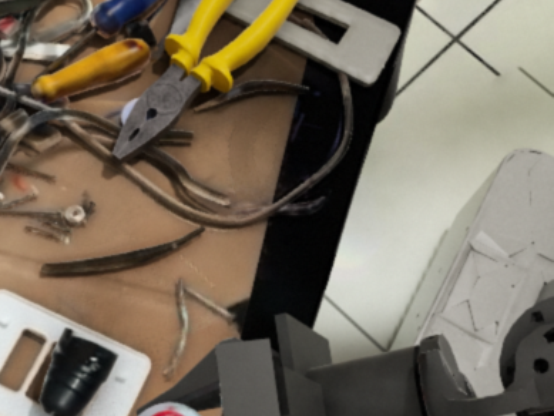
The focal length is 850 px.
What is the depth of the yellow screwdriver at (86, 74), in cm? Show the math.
Physical size ≈ 9.2 cm
Opposite edges: (34, 98), (149, 47)
Size in pixels = sqrt((149 - 34)^2 + (98 - 47)^2) = 126 px
Distance from the camera = focal length * physical size / size in pixels = 850 * 9.2 / 126 = 62.1 cm
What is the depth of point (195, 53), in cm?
60.7
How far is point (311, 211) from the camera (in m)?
0.60
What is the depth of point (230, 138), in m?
0.62
